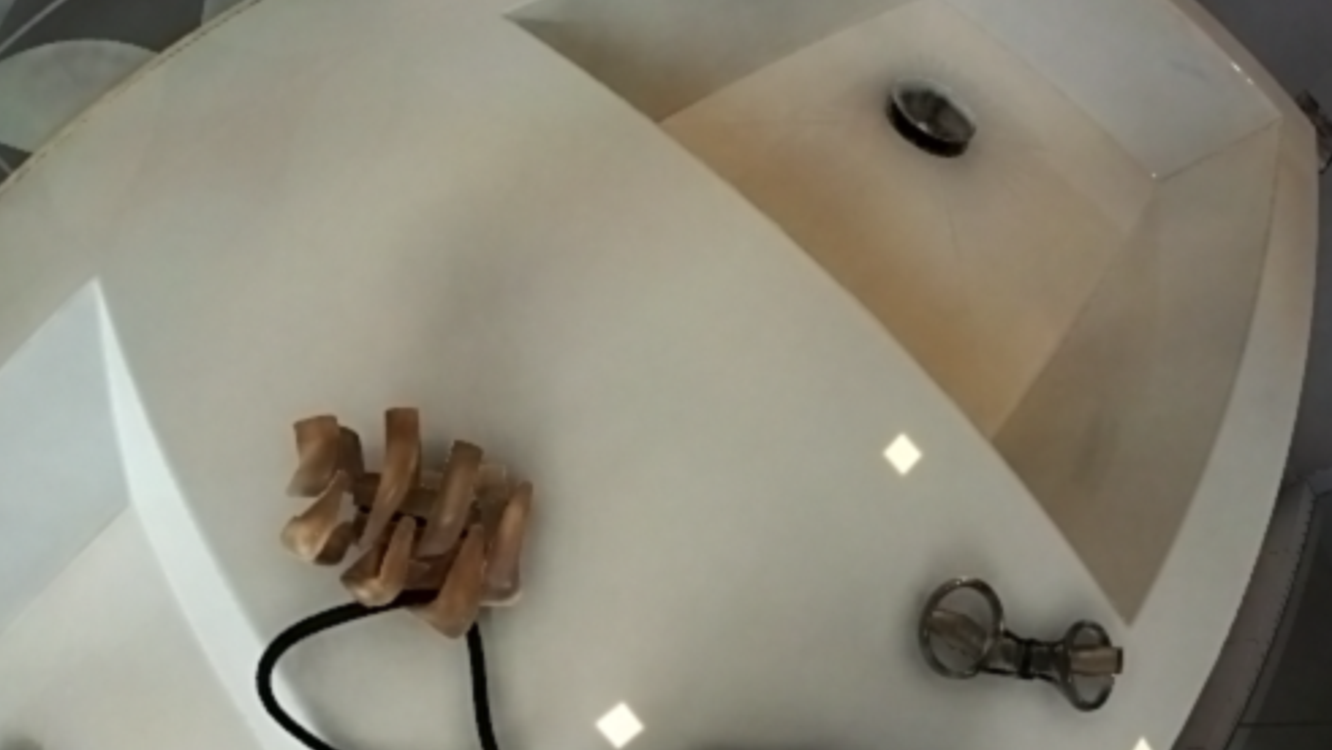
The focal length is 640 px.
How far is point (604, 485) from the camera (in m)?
0.16
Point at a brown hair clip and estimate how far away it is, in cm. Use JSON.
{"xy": [419, 531], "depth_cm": 14.1}
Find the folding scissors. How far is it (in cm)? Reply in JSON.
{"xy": [993, 653], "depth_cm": 13.8}
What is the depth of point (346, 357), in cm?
17.4
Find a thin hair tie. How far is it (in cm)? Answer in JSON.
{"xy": [477, 656], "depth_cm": 14.3}
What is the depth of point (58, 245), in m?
0.19
